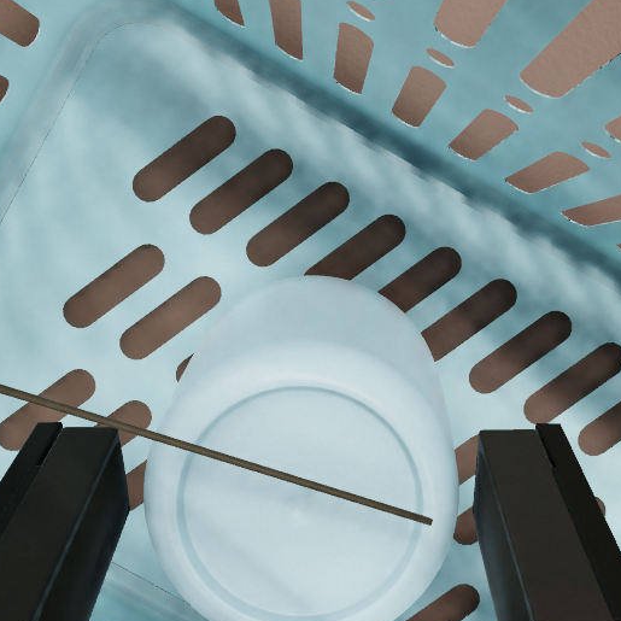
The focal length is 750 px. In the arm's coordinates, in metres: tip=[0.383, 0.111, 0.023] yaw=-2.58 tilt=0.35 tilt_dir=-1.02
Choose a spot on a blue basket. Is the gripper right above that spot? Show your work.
Blue basket: at (37, 218)
Going straight down, the gripper lands at: (311, 382)
Offset right in the picture ≈ -0.076 m
Offset up in the picture ≈ 0.047 m
Picture right, in the arm's axes = (cos(yaw), sin(yaw)) = (cos(-2.58), sin(-2.58)) = (-0.846, -0.533)
Picture up, in the arm's axes = (-sin(yaw), cos(yaw)) = (0.533, -0.846)
Move = offset right · picture right + offset up · picture up = -0.076 · (-0.846, -0.533) + 0.047 · (0.533, -0.846) = (0.089, 0.001) m
New position = tip + move = (0.383, 0.111) + (0.089, 0.001) = (0.472, 0.112) m
Length of the move = √(0.089² + 0.001²) = 0.089 m
Lined up (within 0.02 m)? 0.089 ≥ 0.02, so no
